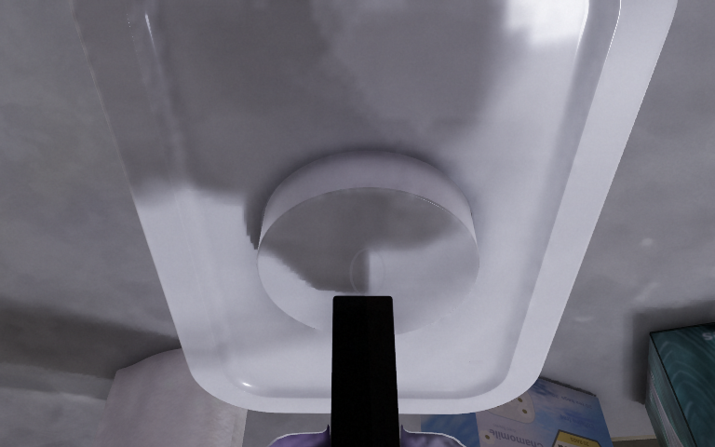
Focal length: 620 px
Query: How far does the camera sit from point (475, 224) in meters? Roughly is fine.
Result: 0.14 meters
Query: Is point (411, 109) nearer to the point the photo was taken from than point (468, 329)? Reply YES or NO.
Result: YES
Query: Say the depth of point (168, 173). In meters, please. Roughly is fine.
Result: 0.13 meters
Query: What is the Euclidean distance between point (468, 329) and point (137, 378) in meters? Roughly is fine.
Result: 0.35 meters
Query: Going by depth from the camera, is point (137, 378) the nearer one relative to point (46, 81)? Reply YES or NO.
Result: NO
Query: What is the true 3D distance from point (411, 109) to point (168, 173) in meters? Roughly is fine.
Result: 0.05 meters
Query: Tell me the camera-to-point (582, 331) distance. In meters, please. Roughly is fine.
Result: 0.44 meters
